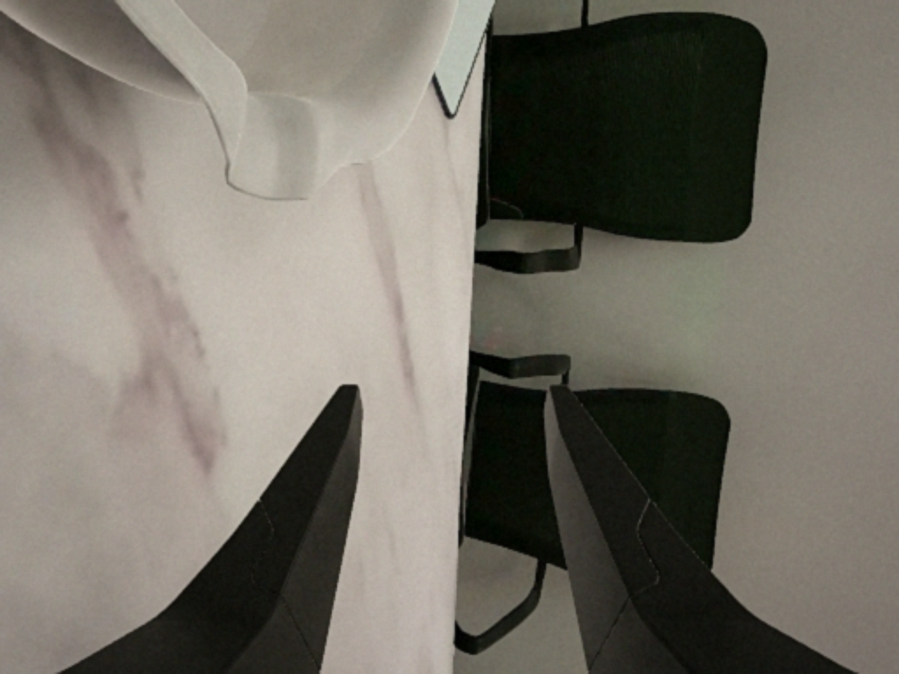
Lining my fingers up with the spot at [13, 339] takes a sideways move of 17.2 cm to the left.
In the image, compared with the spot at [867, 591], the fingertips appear higher.
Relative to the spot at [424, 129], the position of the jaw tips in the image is lower.
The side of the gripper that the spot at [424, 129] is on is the left.
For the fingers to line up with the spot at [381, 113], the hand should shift 2.6 cm to the left.
